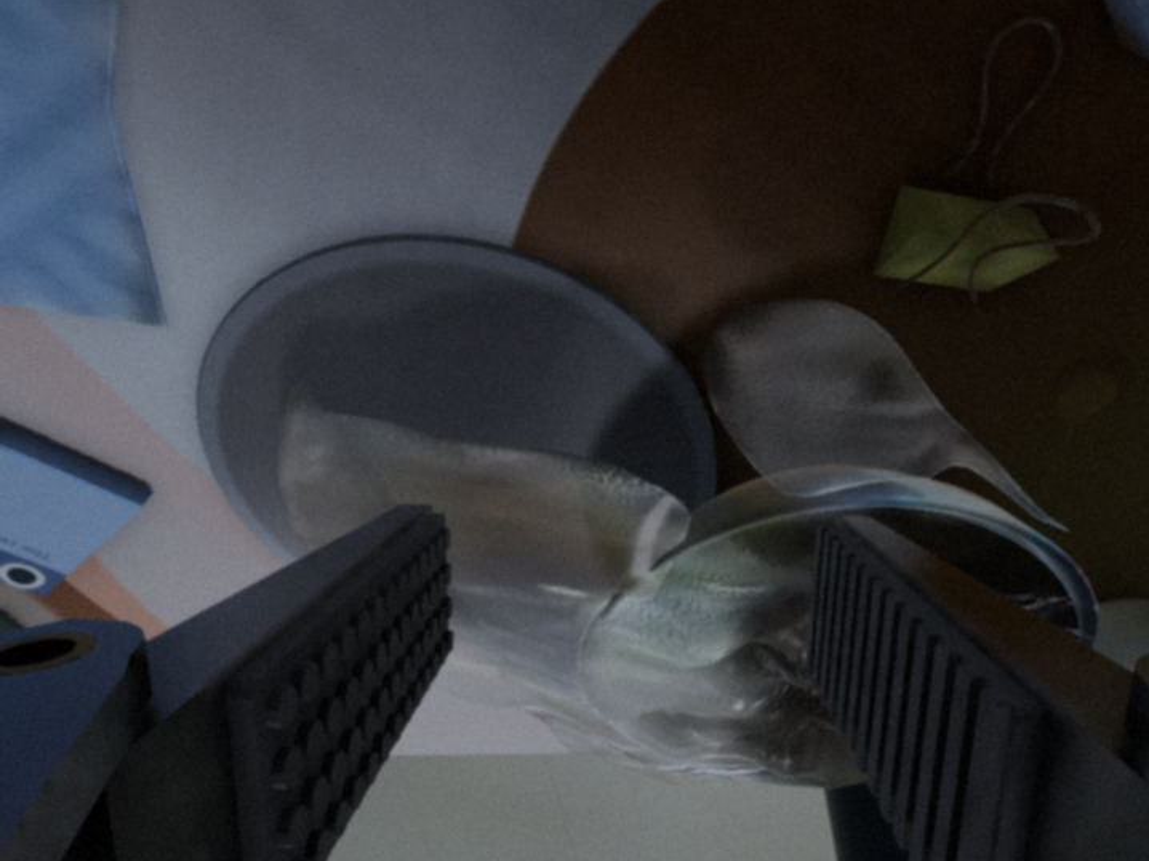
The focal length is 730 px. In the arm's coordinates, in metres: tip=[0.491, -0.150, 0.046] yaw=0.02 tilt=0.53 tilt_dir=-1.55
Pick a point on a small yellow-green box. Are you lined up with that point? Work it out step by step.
Small yellow-green box: at (916, 239)
Spot straight below the gripper: (638, 215)
Gap right in the image ≈ 0.073 m
Gap up in the image ≈ 0.003 m
Image right, in the arm's axes = (cos(yaw), sin(yaw)) = (cos(0.02), sin(0.02)) = (1.000, 0.020)
Image up, in the arm's axes = (-sin(yaw), cos(yaw)) = (-0.020, 1.000)
Move = gap right * image right + gap up * image up = 0.073 * (1.000, 0.020) + 0.003 * (-0.020, 1.000) = (0.073, 0.004) m
Goal = tip + move = (0.491, -0.150) + (0.073, 0.004) = (0.564, -0.146) m
Length of the move = sqrt(0.073^2 + 0.004^2) = 0.073 m
Lined up (within 0.02 m)? 0.073 >= 0.02, so no
